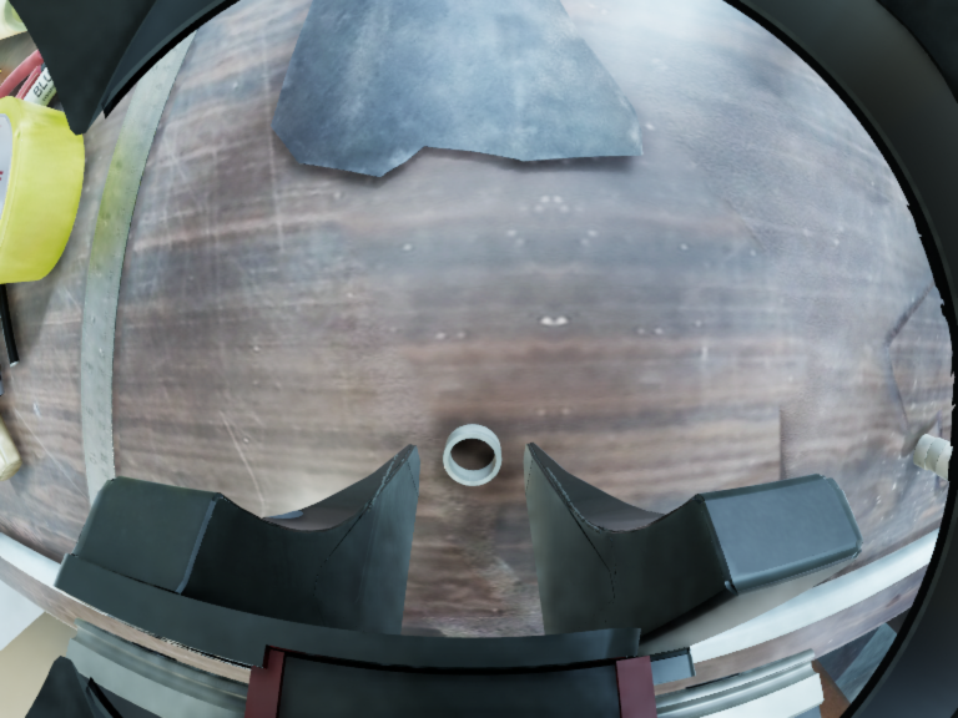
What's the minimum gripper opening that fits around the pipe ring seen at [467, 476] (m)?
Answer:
0.021 metres
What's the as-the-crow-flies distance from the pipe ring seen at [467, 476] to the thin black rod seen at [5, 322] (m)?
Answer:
0.300 metres
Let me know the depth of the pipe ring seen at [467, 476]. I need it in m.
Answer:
0.153 metres
